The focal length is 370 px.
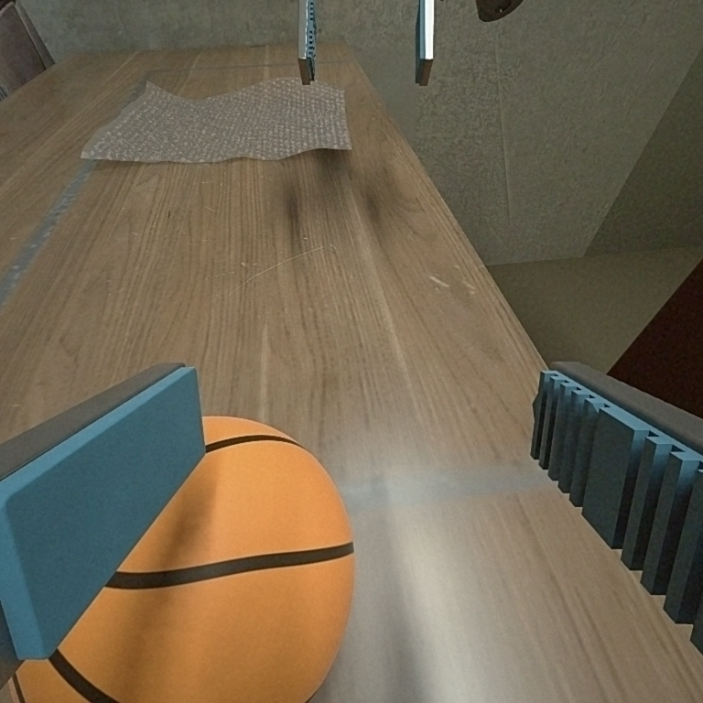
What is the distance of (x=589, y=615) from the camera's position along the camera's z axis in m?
0.190

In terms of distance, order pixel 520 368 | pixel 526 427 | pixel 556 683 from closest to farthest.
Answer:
pixel 556 683 → pixel 526 427 → pixel 520 368

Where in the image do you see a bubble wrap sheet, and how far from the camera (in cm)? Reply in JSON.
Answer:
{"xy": [222, 125], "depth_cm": 63.7}

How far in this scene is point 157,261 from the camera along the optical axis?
390 millimetres

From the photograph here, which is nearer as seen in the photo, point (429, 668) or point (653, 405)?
point (653, 405)

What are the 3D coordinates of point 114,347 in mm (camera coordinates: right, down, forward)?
(-197, -3, 312)

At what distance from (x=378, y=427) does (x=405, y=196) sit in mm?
334

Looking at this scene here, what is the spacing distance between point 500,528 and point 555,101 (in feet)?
5.047

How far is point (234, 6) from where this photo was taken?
984 mm

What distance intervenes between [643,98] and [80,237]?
1.750 m

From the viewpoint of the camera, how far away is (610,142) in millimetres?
1401

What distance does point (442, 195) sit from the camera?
4.840 feet

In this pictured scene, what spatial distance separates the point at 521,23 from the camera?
1092 mm

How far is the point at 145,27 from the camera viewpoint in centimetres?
99.1

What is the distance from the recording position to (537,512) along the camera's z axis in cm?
22.3

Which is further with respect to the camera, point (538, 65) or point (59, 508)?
point (538, 65)

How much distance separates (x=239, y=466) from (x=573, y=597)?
0.625 feet

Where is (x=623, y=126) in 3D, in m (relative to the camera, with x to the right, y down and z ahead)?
(0.993, -0.819, 1.363)
